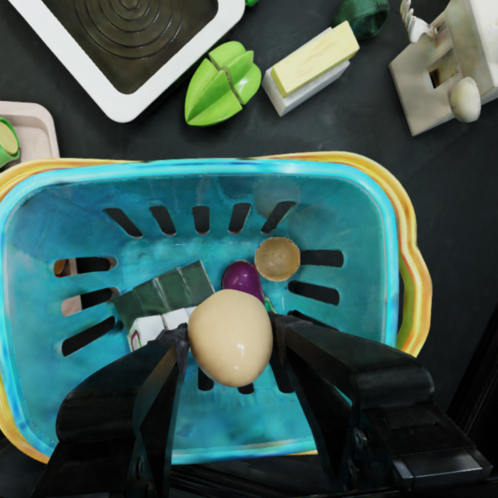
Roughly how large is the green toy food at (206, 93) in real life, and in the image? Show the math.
Physical size ≈ 4.3 cm
Endpoints: (185, 104), (228, 82)
Size in the image = √((228 - 185)² + (104 - 82)²) = 48 px
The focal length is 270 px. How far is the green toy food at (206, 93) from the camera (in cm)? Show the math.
Depth = focal length × physical size / size in the image = 270 × 4.3 / 48 = 24.2 cm
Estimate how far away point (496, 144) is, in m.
0.289
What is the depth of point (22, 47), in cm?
25.9
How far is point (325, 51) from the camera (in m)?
0.239
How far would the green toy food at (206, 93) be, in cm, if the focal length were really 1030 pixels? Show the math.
Depth = focal length × physical size / size in the image = 1030 × 4.3 / 48 = 92.3 cm
